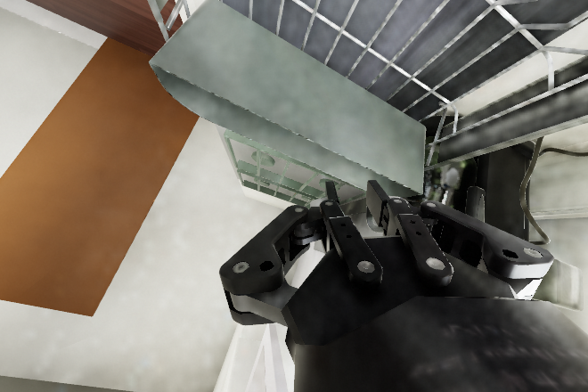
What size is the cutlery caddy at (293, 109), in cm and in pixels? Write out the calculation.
Real span ≈ 30.3 cm
Endpoints: (172, 35), (422, 188)
Span in pixels = √((422 - 172)² + (188 - 35)²) = 293 px
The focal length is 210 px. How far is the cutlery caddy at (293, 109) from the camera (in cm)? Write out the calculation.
Distance from the camera = focal length · real span / span in pixels = 210 · 30.3 / 293 = 21.7 cm
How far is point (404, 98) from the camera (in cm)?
29.6
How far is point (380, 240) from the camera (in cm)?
9.9
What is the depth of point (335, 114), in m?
0.237
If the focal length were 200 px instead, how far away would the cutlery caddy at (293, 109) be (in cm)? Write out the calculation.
Distance from the camera = focal length · real span / span in pixels = 200 · 30.3 / 293 = 20.7 cm
